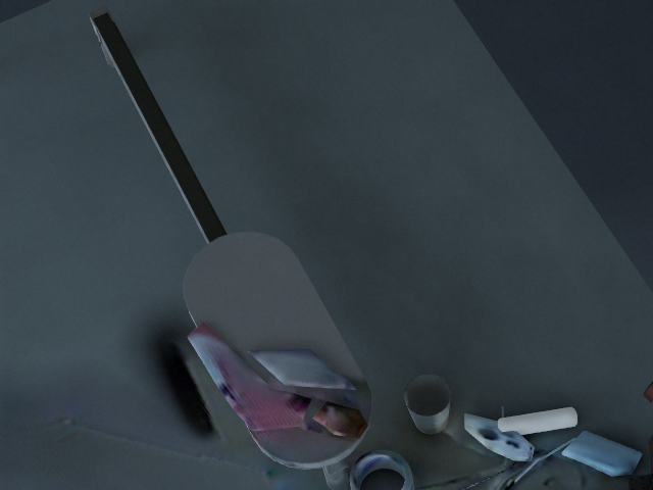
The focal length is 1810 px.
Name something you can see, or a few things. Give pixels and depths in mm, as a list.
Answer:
- pink slab [270, 412]: 2843 mm
- cup [425, 395]: 2973 mm
- clear tape roll [390, 457]: 2902 mm
- pale flat slab [306, 375]: 2866 mm
- pale spotted slab [513, 446]: 2910 mm

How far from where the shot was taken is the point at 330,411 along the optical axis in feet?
9.265

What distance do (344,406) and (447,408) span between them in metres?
0.183

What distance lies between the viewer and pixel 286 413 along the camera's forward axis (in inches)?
111.76

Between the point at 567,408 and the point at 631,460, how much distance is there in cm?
13.2

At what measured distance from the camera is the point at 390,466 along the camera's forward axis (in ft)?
9.622

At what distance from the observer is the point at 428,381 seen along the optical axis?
9.644ft

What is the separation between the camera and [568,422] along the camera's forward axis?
292.1cm

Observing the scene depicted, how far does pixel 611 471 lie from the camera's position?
9.437 feet

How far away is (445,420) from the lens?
2.940 meters

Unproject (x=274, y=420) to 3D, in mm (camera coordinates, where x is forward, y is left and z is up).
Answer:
(2835, 81, -275)

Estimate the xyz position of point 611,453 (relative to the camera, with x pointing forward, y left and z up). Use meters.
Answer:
(2.890, -0.456, -0.334)

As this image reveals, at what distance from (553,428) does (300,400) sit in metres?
0.420

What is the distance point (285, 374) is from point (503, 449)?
374 mm

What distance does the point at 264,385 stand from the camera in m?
2.870
